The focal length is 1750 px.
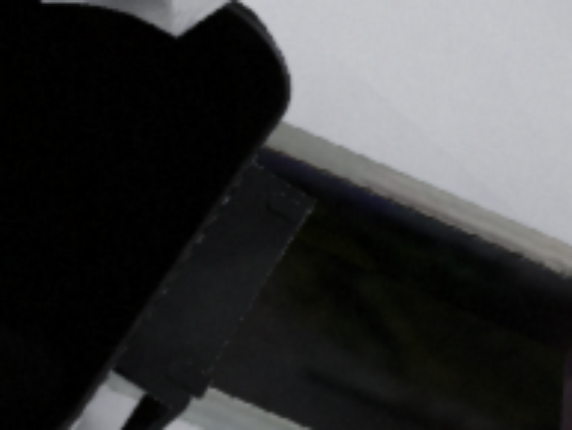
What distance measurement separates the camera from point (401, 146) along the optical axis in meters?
0.75

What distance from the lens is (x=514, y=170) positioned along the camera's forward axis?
0.76m

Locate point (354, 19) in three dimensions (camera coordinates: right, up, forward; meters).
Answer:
(0.030, 0.087, 0.788)

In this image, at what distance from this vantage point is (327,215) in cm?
73.2

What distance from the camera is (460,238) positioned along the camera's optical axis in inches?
28.65

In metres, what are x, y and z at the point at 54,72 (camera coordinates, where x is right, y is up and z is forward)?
(-0.070, 0.044, 0.531)

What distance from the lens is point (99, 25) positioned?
1.688 feet

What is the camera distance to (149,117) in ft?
1.73

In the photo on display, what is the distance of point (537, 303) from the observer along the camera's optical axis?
2.445 feet

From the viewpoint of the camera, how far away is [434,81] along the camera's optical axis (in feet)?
2.56

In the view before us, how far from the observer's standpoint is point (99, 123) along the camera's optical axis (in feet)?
1.76
